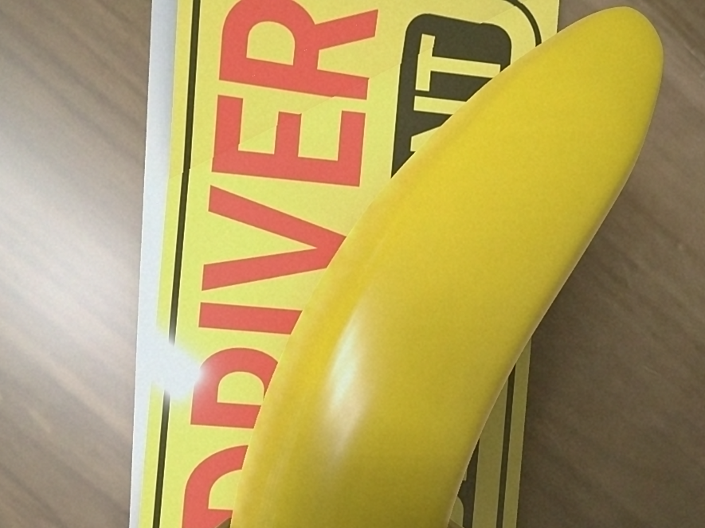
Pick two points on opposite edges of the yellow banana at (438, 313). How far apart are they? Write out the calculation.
True size ≈ 3.1 cm
Endpoints: (329, 264), (522, 351)
Size in pixels = √((522 − 329)² + (351 − 264)²) = 212 px
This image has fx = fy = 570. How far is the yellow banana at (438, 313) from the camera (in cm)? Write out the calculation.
Distance = focal length × true size ÷ size in pixels = 570 × 3.1 ÷ 212 = 8.3 cm
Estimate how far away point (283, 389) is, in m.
0.084
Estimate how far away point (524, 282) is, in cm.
7.8
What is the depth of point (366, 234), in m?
0.083
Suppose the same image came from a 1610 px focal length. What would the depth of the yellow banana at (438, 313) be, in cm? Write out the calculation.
Distance = focal length × true size ÷ size in pixels = 1610 × 3.1 ÷ 212 = 23.5 cm
